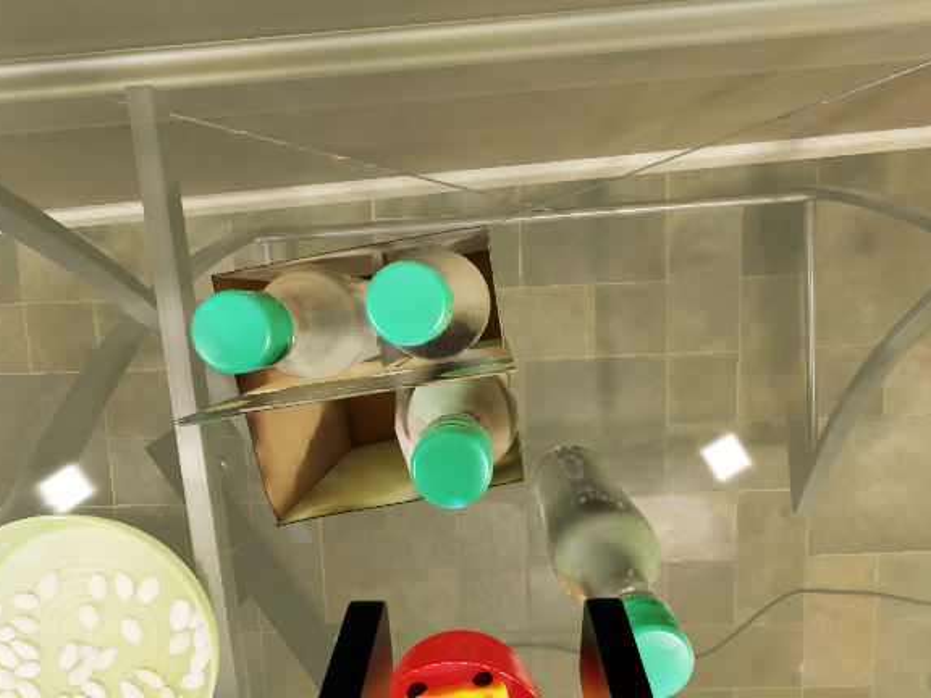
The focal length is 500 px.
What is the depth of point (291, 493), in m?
0.229
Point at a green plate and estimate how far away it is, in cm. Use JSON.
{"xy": [47, 540], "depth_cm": 32.6}
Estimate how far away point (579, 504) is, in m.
0.226
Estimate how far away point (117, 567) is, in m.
0.327
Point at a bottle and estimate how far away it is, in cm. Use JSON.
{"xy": [615, 566], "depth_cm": 19.4}
